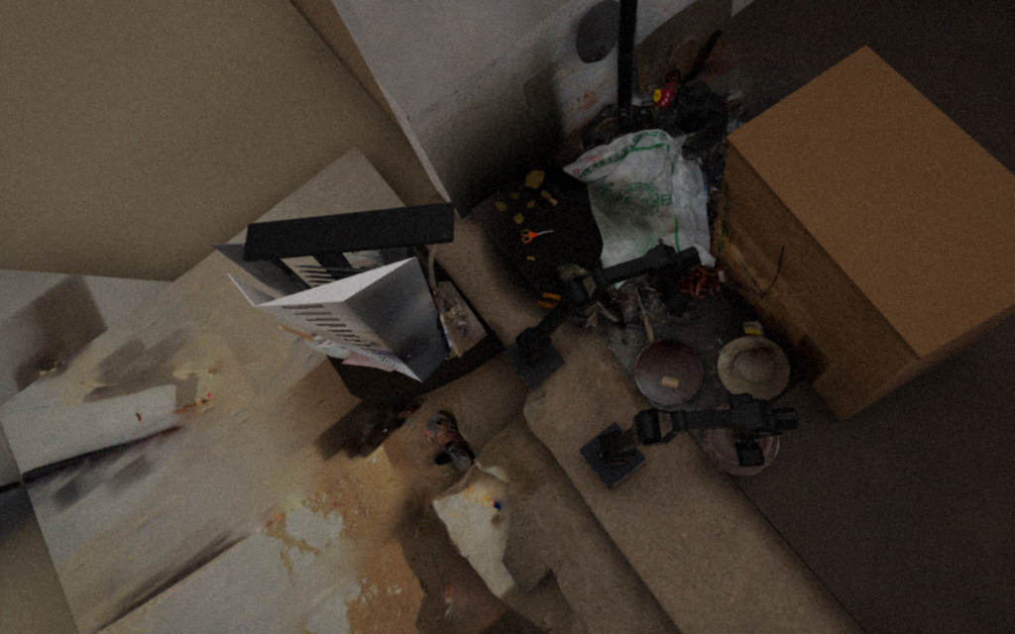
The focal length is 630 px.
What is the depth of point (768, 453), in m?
1.704
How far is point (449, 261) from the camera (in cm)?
229.9
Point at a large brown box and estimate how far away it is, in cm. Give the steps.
Location: (904, 174)
Edge pixels: (776, 103), (966, 348)
Size in the image = sqrt((966 - 776)^2 + (348 - 103)^2) = 310 px
Real size: about 73.9 cm
Depth = focal length * real size / size in the image = 630 * 73.9 / 310 = 150.2 cm
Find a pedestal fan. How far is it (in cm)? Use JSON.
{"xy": [627, 12], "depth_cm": 163.7}
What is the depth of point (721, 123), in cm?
217.3
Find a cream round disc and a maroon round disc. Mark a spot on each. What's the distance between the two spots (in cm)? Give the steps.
Cream round disc: at (754, 358), depth: about 183.7 cm
Maroon round disc: at (648, 367), depth: about 192.8 cm
Offset across the image: about 29.2 cm
Depth offset = 192.8 - 183.7 = 9.1 cm
Total distance = sqrt(offset across the image^2 + depth offset^2) = sqrt(29.2^2 + 9.1^2) = 30.6 cm
